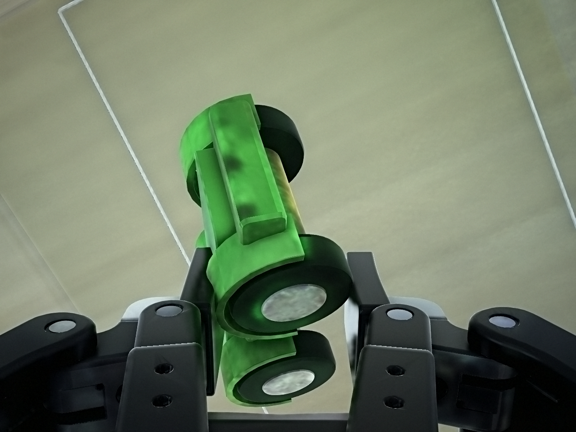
Question: From this vantage point, how far off is pixel (139, 412)?
[1] 0.083 m [2] 0.165 m [3] 0.232 m [4] 0.117 m
Answer: 1

Question: Which one is less deep in the scene, pixel (273, 348) or pixel (490, 325)?
[1] pixel (490, 325) [2] pixel (273, 348)
Answer: 1

Question: Of the two, pixel (552, 374) and the green toy located at (298, 283), which is closest to the camera?
[1] pixel (552, 374) [2] the green toy located at (298, 283)
Answer: 1

Question: How far is the green toy located at (298, 283) away from pixel (227, 241)?
[1] 0.035 m [2] 0.018 m
Answer: 2

Question: For the log: distance between pixel (490, 325) and pixel (248, 225)?
[1] 0.050 m [2] 0.075 m [3] 0.033 m
Answer: 1

Question: What's the straight distance from pixel (552, 374) over to pixel (273, 348)?
[1] 0.080 m [2] 0.046 m
Answer: 1

Question: Camera distance of pixel (395, 330)?
[1] 0.116 m [2] 0.053 m
Answer: 1

